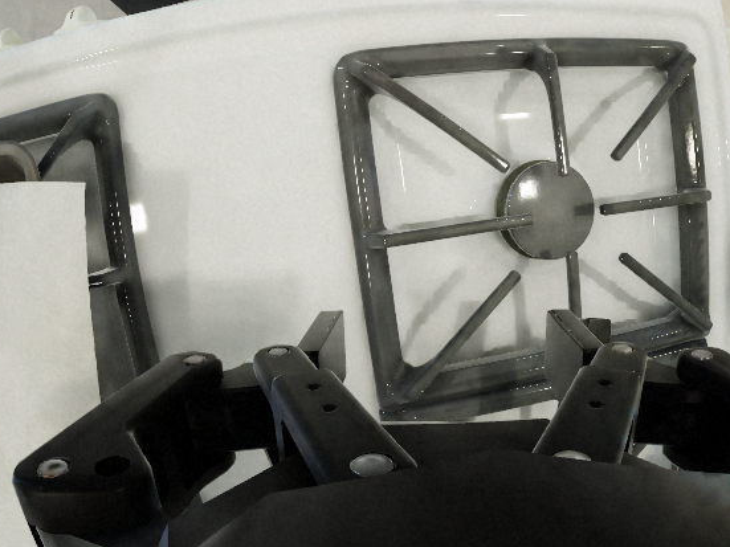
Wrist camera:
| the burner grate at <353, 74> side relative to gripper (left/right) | Left. |
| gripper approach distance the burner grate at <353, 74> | 6 inches. |
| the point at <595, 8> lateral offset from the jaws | Right 5 inches. |
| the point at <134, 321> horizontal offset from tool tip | Left 7 inches. |
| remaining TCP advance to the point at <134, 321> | 5 inches. |
